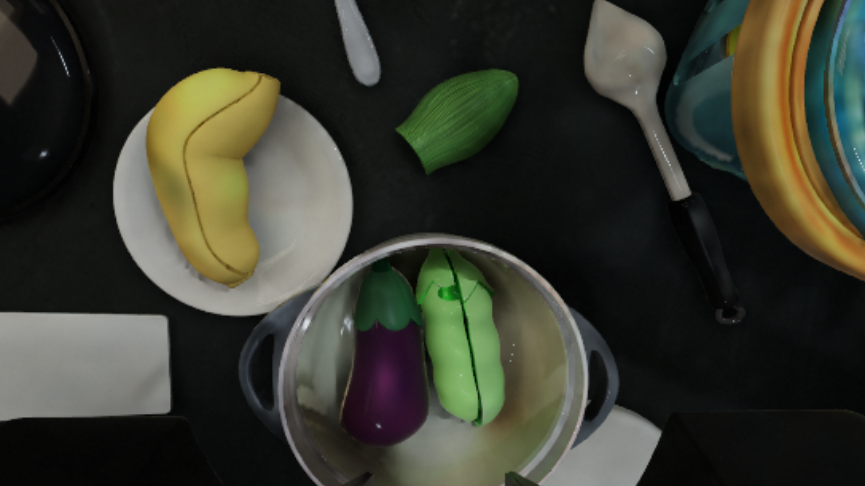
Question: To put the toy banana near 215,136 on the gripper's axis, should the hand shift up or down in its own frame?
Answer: up

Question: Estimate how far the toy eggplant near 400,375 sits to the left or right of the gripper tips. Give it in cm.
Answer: left 1.6 centimetres

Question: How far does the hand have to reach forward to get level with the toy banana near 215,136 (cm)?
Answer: around 7.4 centimetres

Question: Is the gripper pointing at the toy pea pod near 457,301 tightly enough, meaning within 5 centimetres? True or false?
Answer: true

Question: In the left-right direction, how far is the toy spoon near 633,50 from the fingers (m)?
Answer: right 0.083 metres

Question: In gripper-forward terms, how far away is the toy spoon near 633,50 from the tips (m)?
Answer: around 0.120 metres

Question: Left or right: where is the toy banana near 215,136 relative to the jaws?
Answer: left

